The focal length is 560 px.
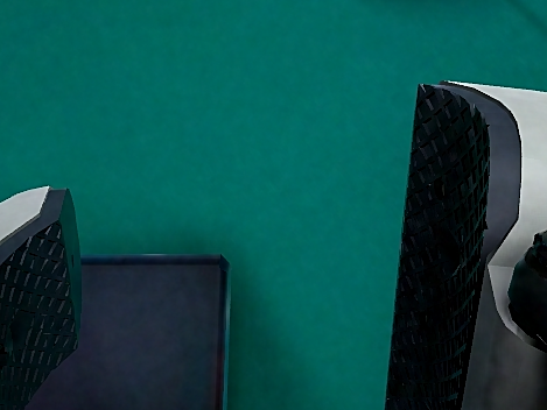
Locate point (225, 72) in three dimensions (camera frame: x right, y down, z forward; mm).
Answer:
(-15, -41, 173)

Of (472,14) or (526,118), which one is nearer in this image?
(526,118)

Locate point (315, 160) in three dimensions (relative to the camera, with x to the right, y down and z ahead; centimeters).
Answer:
(1.2, -1.3, 16.6)

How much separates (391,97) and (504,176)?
128 millimetres

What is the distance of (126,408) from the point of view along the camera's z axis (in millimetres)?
123

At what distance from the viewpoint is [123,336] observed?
0.129 m

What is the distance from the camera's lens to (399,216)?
161mm

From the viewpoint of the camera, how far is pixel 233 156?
166 mm

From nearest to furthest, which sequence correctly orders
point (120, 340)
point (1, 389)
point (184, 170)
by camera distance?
point (1, 389), point (120, 340), point (184, 170)

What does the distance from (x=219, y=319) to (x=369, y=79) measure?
3.48 inches

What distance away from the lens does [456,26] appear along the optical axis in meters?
0.177

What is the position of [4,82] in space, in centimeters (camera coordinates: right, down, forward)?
(-8.4, -3.8, 17.3)

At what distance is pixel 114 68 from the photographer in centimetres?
17.4

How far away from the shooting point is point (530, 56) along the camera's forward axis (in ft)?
0.572

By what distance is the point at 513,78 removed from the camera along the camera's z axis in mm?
172

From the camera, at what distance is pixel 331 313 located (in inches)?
6.06

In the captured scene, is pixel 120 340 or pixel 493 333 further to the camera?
pixel 120 340

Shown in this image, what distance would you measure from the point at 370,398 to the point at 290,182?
0.205 feet

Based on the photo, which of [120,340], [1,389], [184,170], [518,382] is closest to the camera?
[518,382]

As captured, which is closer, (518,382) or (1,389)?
(518,382)

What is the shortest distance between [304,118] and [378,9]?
0.045 meters

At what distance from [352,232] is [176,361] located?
0.062 metres

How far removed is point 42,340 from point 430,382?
1.98 inches
